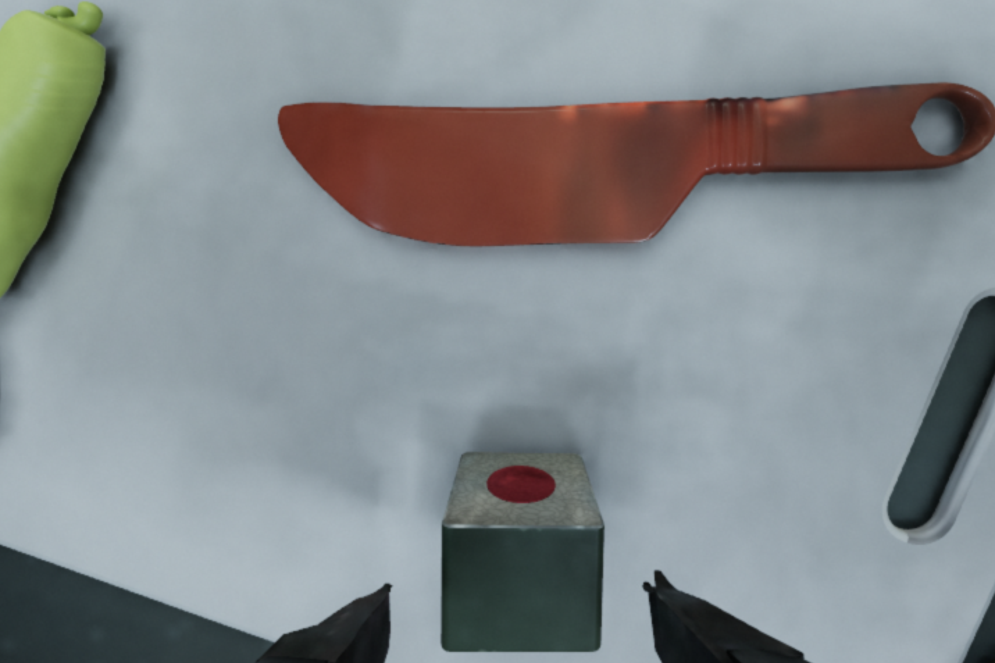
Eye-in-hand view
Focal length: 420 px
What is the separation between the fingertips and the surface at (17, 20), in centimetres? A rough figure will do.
Close to 19 cm.
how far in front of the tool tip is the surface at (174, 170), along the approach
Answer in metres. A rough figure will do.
0.03 m or so.
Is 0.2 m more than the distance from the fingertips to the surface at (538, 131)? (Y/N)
Y
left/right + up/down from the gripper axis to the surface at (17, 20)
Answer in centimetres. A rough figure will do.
Move the gripper 12 cm left and 14 cm up.
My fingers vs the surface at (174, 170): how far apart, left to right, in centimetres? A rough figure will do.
Maybe 10 cm left.
